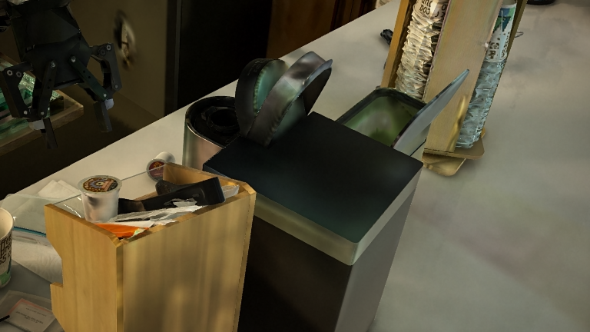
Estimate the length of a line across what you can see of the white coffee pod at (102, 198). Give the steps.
Actual size ≈ 4.0 cm
Edge pixels: (82, 198), (118, 198)
Size in the image = 118 - 82 = 36 px
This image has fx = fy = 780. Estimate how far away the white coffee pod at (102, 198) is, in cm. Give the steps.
Distance from the camera = focal length · actual size / size in the image = 780 · 4.0 / 36 = 86.7 cm
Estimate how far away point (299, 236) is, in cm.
95.8
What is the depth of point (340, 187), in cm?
98.9
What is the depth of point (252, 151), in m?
1.022
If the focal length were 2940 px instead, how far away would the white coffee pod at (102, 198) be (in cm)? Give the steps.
Distance from the camera = focal length · actual size / size in the image = 2940 · 4.0 / 36 = 326.7 cm
